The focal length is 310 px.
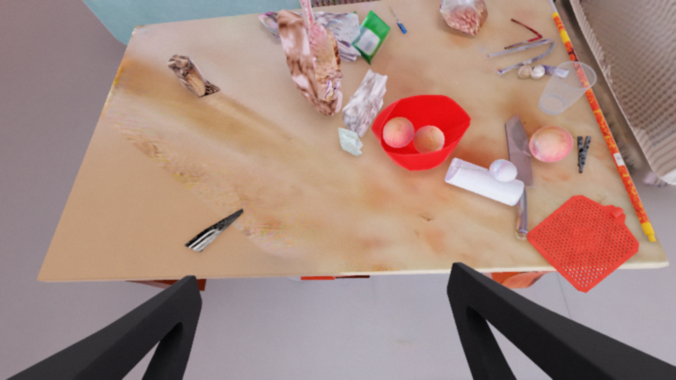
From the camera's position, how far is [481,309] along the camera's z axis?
0.090m

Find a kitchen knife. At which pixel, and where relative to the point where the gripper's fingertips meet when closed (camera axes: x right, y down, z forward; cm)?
(519,135), offset (40.8, -15.5, 57.4)

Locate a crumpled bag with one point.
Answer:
[372, 91]

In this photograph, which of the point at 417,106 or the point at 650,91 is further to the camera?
the point at 650,91

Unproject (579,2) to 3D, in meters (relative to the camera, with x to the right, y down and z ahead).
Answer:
(0.992, -0.772, 1.264)

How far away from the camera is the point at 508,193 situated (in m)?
0.593

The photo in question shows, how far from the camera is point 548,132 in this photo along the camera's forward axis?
0.614 m

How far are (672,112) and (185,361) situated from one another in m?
1.343

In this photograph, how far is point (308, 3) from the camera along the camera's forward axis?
0.614m

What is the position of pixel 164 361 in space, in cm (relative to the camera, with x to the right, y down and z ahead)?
(-5.1, 5.0, 9.0)

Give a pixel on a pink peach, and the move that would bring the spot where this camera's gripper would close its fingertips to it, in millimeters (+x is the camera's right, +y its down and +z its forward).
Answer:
[540, 148], offset (412, -117, 509)

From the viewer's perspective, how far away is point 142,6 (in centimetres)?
130.2

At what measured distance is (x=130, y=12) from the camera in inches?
52.19

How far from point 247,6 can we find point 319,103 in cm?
93.0

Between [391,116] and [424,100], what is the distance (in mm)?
84

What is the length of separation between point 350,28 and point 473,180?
54.8 centimetres

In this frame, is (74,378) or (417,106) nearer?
(74,378)

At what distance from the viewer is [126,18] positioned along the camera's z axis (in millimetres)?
1351

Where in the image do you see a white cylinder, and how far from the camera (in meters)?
(507, 186), 0.593 meters

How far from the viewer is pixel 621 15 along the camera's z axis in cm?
106.3

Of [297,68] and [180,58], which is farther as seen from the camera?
[180,58]
